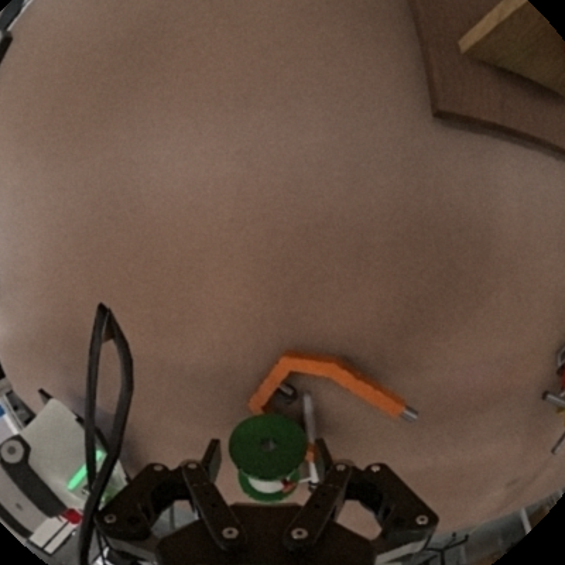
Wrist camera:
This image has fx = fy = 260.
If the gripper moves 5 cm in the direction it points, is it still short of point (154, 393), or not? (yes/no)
yes
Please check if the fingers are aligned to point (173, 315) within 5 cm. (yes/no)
no
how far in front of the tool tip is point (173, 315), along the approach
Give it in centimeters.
2.8 cm
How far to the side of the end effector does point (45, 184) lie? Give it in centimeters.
left 27.0 cm
